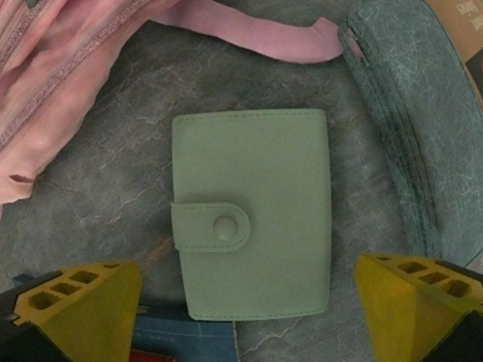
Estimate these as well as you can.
How much distance separates the camera from the blue grey pencil case at pixel (420, 85)?
~8.1 centimetres

Guess how far the green wallet at pixel (235, 257) is from the lens.
~9.9 centimetres

Let's figure out how wide the green wallet at pixel (235, 257) is.
~7.3 centimetres

